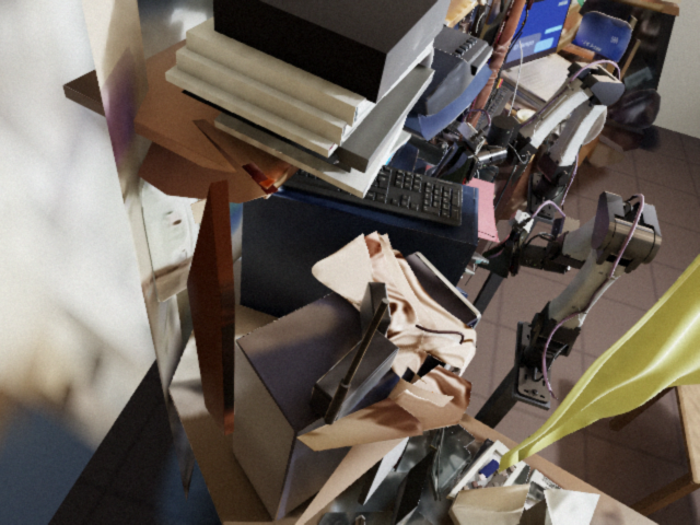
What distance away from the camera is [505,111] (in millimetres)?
2090

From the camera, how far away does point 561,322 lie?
1.041m

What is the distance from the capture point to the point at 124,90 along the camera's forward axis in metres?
0.687

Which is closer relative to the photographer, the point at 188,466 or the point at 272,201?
the point at 272,201

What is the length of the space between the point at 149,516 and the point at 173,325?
855 mm

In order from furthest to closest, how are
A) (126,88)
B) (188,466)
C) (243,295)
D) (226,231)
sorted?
(188,466) → (243,295) → (126,88) → (226,231)

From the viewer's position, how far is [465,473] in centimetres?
108.7

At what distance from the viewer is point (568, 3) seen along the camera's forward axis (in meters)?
2.311

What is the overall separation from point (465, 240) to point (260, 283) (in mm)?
496

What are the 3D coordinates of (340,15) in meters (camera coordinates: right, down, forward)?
(-0.011, -0.280, 0.595)

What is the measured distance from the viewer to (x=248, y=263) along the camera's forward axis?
1.198m

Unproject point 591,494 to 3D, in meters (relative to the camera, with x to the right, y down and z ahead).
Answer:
(0.433, 0.417, 0.939)

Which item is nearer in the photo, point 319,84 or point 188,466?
point 319,84

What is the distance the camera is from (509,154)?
134.8 cm

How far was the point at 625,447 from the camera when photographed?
2094 millimetres

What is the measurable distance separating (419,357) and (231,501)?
0.508 meters

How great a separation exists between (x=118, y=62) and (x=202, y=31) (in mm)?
115
